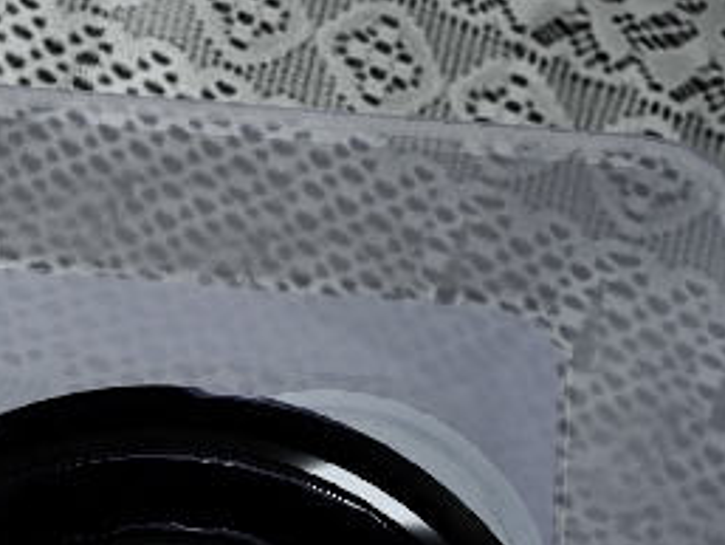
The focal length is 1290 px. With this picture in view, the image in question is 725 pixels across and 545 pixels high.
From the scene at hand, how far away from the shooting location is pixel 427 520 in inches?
5.71

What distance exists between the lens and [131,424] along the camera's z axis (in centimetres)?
15.0

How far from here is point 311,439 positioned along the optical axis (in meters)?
0.149

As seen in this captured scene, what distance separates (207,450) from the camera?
149 millimetres

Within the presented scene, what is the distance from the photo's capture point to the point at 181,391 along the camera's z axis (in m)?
0.147

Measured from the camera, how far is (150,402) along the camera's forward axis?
0.147 m

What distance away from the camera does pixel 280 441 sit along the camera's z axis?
15.0 cm

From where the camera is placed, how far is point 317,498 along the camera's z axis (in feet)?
0.482
